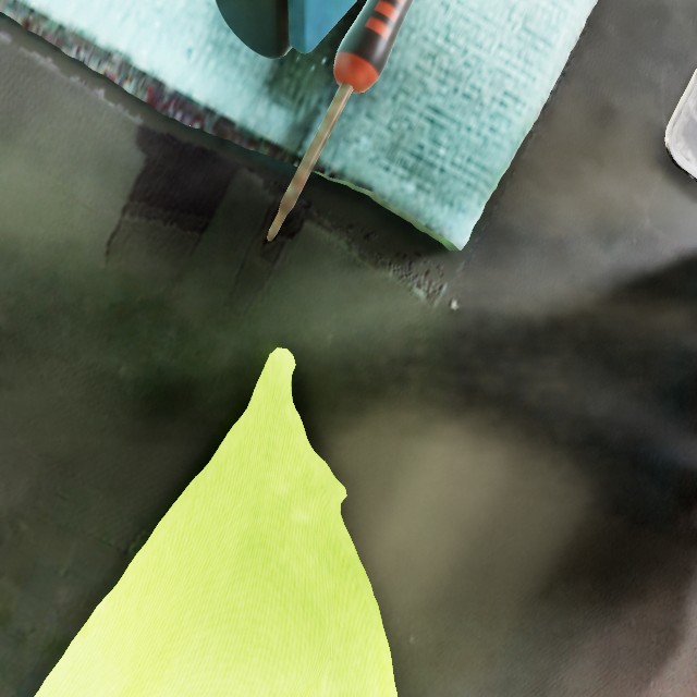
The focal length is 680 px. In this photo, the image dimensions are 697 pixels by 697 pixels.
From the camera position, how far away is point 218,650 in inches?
5.07

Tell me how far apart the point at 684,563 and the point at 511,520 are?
0.050 m

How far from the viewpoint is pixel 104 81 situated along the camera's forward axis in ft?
0.435

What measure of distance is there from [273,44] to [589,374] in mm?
102

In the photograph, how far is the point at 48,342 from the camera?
0.133 meters

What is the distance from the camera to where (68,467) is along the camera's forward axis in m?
0.135

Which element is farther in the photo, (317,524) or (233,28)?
(317,524)

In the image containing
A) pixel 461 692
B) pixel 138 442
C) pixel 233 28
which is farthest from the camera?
pixel 461 692

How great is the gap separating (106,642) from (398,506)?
0.066 meters

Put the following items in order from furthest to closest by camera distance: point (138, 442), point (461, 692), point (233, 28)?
point (461, 692) > point (138, 442) > point (233, 28)

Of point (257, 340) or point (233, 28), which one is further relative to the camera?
point (257, 340)

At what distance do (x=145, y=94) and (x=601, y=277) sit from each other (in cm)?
10.8

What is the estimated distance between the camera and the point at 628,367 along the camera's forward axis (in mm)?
164

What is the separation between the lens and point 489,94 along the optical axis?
0.145m

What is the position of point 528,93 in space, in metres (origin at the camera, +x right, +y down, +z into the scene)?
(0.039, -0.055, 0.146)

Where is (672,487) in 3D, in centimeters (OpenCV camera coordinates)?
(8.1, 3.5, 16.9)

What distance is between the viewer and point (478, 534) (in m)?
0.158

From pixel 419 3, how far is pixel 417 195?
1.58 inches

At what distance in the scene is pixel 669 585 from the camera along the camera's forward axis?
0.171 meters

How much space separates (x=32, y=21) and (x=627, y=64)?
128mm

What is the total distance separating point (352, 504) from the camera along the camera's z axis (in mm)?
150

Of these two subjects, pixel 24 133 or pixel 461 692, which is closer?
pixel 24 133

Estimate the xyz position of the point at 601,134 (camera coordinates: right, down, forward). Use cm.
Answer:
(5.9, -5.0, 15.9)
